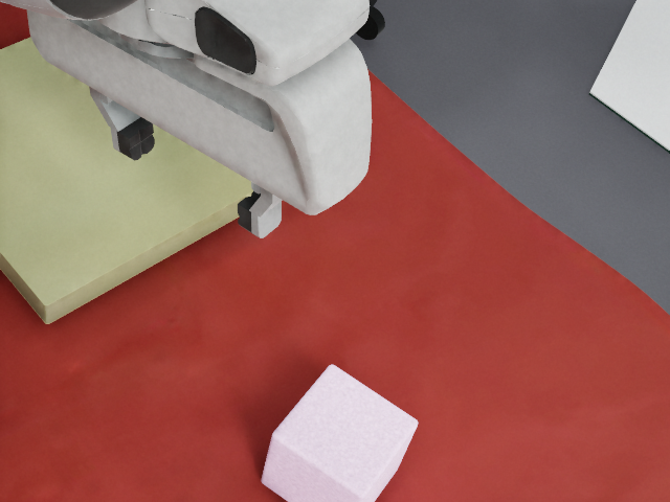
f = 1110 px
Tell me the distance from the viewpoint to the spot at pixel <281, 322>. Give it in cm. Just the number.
70.0
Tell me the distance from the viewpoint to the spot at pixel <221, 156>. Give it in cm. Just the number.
52.7
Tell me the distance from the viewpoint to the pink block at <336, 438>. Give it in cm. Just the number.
59.1
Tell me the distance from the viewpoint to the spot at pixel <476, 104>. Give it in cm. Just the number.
193.1
